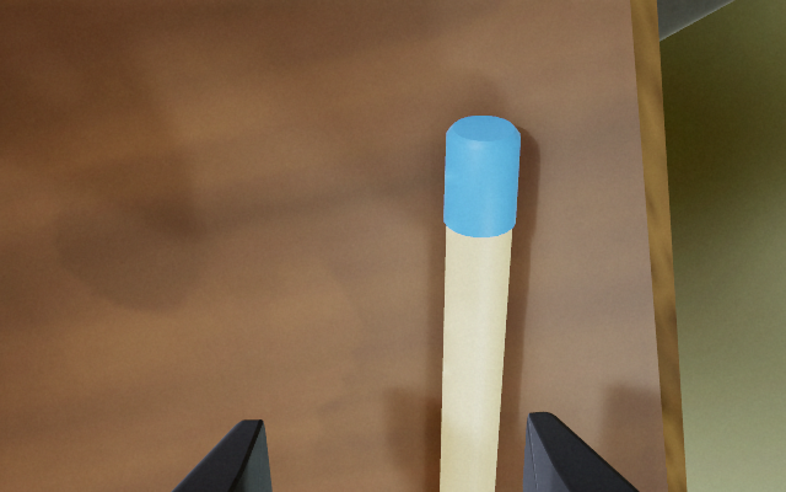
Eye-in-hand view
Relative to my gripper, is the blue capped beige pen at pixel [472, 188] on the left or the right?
right
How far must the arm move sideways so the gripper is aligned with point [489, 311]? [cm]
right: 1.3
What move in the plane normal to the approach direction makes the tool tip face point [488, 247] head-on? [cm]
right: 1.3, then up: 1.9
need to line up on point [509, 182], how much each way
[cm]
right: 1.5, then up: 2.8
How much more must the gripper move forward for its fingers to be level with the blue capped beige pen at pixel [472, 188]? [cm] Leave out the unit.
1.9
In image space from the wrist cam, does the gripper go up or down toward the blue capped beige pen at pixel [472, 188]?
up
